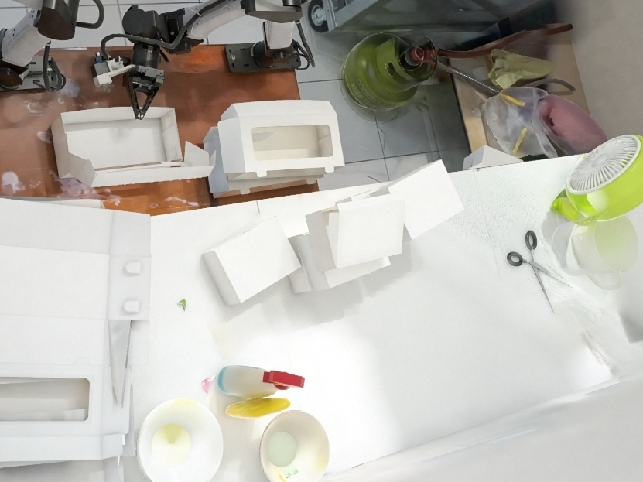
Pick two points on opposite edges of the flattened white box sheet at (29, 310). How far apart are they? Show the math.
True size: about 43.9 cm
Edges: (24, 461), (33, 202)
Size in the image = sqrt((33 - 24)^2 + (461 - 202)^2) = 259 px
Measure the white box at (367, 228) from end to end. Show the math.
True size: about 18.7 cm
Edges: (311, 242), (403, 220)
Size in the image = sqrt((403 - 311)^2 + (242 - 220)^2) = 95 px
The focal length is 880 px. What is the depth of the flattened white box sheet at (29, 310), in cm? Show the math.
Distance = focal length * true size / size in the image = 880 * 43.9 / 259 = 149.2 cm
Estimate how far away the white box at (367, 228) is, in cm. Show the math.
Distance = focal length * true size / size in the image = 880 * 18.7 / 95 = 173.2 cm
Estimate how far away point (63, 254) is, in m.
1.575
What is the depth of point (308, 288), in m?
1.806
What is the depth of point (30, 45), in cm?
163.7
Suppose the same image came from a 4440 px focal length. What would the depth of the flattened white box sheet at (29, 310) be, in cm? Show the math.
Distance = focal length * true size / size in the image = 4440 * 43.9 / 259 = 752.6 cm
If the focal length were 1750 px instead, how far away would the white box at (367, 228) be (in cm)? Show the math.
Distance = focal length * true size / size in the image = 1750 * 18.7 / 95 = 344.5 cm
